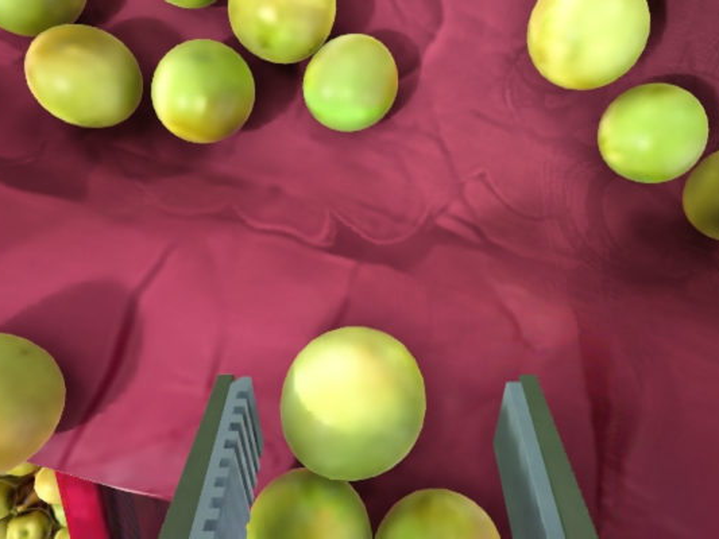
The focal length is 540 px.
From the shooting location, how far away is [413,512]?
0.428ft

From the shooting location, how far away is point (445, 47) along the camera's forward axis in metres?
0.200

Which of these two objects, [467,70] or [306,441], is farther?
[467,70]

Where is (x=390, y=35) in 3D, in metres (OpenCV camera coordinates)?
(0.011, -0.086, 0.200)

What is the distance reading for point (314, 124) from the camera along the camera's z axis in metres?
0.204

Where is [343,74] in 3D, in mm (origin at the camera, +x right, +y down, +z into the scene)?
(-5, -64, 178)

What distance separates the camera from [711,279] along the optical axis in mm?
195

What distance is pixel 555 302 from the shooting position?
0.175 m

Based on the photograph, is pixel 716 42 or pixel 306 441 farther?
pixel 716 42

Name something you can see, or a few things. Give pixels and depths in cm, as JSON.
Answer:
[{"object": "yellow-green fruit", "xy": [352, 421], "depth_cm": 11.4}]

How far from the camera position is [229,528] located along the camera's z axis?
4.04 inches

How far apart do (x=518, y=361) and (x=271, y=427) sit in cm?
7.3

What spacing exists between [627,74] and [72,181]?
199 mm

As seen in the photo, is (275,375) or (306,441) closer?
(306,441)

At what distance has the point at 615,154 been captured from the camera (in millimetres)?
182

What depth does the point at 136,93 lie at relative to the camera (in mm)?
186

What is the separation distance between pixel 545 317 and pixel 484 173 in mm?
59

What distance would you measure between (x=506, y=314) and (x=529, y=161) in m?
0.069
